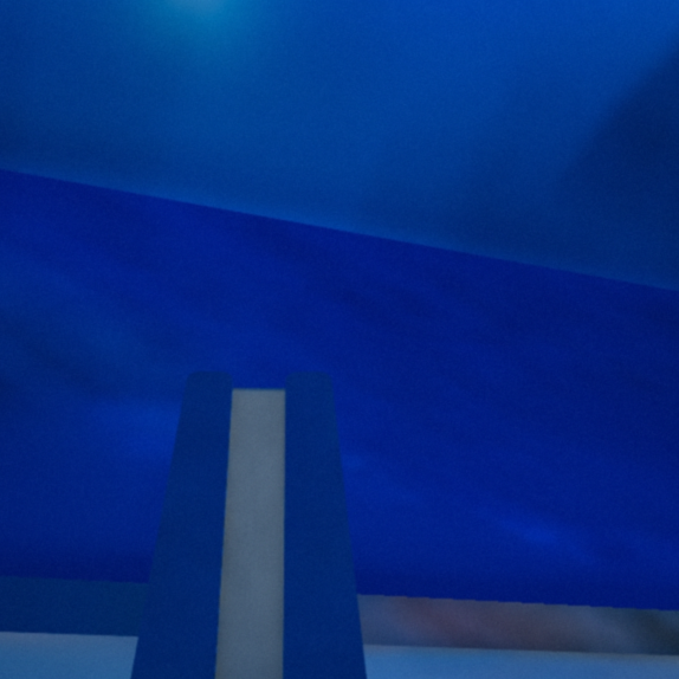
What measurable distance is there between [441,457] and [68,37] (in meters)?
0.145

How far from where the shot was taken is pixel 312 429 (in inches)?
3.56

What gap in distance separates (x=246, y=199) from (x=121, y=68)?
0.056 m

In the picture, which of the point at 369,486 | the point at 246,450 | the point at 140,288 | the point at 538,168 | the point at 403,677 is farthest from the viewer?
the point at 538,168

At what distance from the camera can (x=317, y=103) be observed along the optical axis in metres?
0.281

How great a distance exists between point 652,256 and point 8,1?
0.219 meters

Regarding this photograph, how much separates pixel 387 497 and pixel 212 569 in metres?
0.169

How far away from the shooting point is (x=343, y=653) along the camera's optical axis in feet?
0.243

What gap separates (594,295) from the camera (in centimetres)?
34.1

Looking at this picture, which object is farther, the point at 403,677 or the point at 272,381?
the point at 272,381

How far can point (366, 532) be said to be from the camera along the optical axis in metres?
0.236

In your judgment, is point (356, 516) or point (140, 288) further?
point (140, 288)

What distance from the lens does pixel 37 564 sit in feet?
0.656

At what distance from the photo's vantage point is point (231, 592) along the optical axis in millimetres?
78

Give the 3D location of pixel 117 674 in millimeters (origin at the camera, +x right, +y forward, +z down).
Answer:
(-46, 203, 70)

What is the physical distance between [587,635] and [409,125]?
14.8cm

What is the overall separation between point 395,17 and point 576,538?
144 mm

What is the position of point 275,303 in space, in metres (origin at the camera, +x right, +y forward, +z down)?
(-0.018, 0.281, -0.010)

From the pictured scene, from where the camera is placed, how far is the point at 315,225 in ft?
1.028

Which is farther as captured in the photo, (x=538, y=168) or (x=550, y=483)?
(x=538, y=168)

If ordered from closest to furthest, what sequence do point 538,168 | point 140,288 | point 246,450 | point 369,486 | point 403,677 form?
point 246,450 → point 403,677 → point 369,486 → point 140,288 → point 538,168

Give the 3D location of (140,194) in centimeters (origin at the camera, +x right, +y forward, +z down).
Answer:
(-5.9, 29.4, -4.3)

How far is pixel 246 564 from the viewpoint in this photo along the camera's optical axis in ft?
0.263
